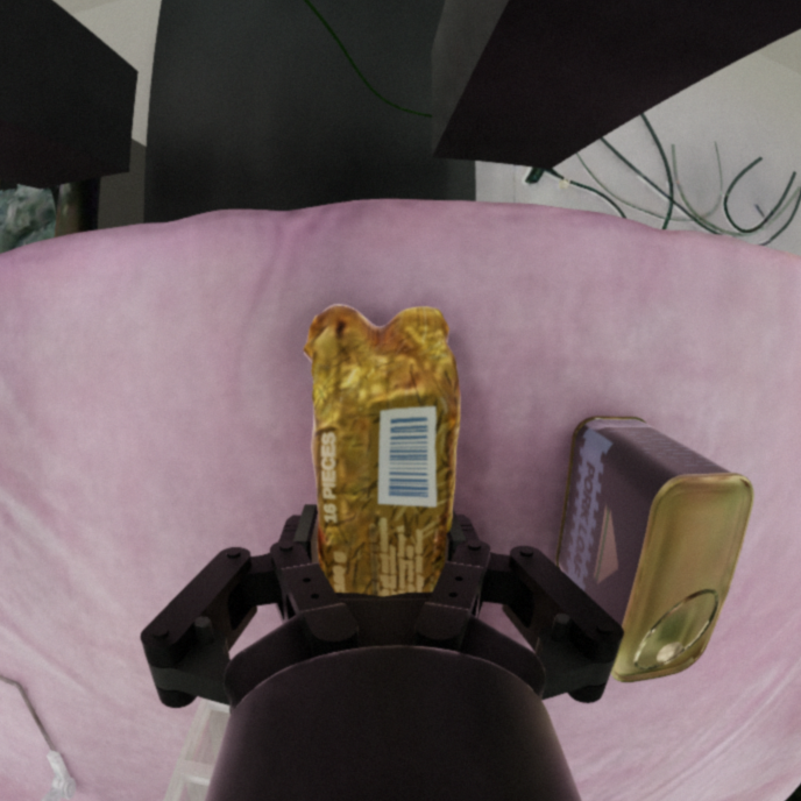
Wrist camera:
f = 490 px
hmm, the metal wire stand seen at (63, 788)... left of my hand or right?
left

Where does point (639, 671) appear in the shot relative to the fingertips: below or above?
below

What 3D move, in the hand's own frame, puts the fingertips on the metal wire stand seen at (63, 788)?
left: 28.4 cm, down: 30.3 cm and forward: 1.4 cm

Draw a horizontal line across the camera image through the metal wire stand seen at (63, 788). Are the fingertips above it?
yes

